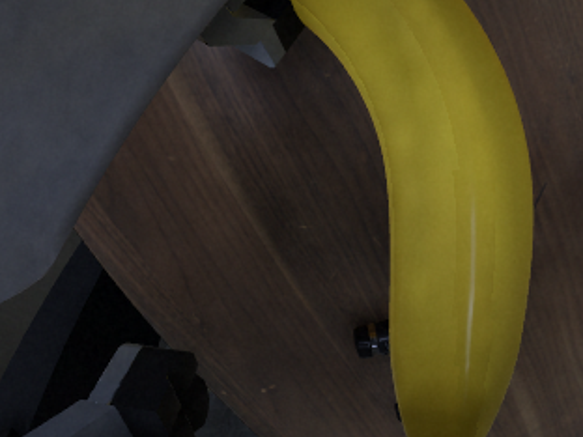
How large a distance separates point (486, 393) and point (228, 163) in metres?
0.214

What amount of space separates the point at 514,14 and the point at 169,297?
27.9cm

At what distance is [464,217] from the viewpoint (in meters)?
0.091

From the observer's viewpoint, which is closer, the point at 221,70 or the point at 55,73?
the point at 55,73

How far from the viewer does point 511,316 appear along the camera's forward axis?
94 mm

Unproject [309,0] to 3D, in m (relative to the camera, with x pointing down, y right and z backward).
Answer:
(-0.050, 0.002, -0.107)

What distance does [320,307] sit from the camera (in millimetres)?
331

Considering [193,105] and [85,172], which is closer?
[85,172]

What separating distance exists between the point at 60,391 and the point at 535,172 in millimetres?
523

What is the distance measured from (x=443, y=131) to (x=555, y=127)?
0.705 feet

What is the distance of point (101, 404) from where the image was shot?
0.079 m

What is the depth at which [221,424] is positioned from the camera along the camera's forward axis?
44.68 inches

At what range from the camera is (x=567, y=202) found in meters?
0.288

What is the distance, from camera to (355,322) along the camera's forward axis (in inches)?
13.27

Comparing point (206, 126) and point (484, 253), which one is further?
point (206, 126)

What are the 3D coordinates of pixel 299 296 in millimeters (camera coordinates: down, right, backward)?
(51, 5, -326)

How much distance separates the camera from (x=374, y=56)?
0.101 metres

